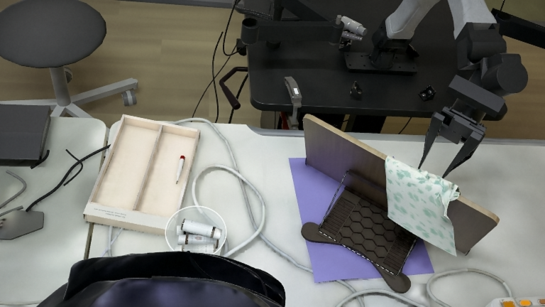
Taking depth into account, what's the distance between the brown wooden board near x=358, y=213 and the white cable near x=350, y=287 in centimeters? about 18.4 centimeters
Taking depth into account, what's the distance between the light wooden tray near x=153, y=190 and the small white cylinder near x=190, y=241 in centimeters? about 17.8 centimeters
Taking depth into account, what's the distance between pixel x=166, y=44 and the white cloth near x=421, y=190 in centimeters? about 189.7 centimeters
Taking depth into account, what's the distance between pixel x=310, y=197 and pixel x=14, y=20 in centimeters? about 124.0 centimeters
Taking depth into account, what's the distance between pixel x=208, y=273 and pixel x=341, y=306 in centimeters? about 52.7 centimeters
